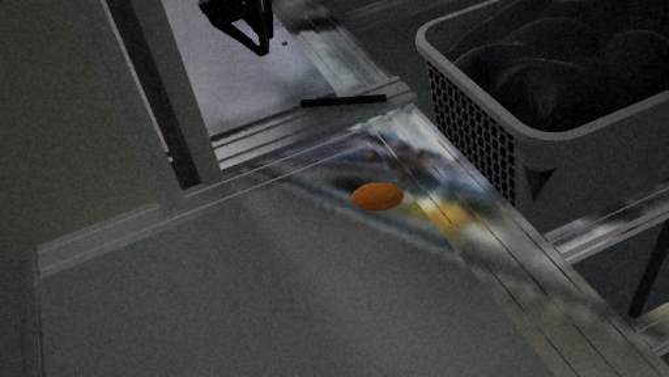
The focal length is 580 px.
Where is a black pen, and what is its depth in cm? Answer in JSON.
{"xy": [344, 101], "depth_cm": 80.1}
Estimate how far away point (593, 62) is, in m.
0.839
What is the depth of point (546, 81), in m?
0.789
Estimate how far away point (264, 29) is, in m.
0.732
